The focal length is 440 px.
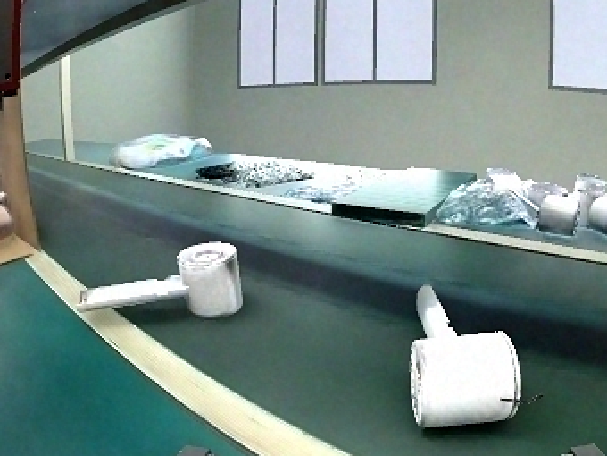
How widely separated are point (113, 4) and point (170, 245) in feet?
2.17

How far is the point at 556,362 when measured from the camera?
0.29 metres

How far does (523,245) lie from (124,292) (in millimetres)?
485

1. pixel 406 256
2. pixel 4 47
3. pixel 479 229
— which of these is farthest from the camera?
pixel 479 229

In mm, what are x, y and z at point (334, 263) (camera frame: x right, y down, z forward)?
(37, 43, 520)

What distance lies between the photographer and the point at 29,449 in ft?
0.73

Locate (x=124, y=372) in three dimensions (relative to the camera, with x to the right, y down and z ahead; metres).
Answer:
(-0.144, 0.112, 0.314)

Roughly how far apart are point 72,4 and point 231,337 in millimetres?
873

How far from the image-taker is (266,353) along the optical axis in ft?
1.13

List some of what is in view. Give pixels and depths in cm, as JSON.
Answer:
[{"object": "white fan housing", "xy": [445, 381], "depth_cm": 22.2}]

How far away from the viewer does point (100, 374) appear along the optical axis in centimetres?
31.0

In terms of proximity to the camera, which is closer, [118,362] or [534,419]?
[534,419]

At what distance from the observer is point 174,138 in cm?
142.0

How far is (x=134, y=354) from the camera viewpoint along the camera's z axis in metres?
0.34

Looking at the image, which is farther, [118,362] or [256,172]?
[256,172]

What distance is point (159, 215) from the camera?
2.498ft

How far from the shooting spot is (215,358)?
0.34m

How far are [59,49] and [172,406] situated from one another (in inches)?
60.34
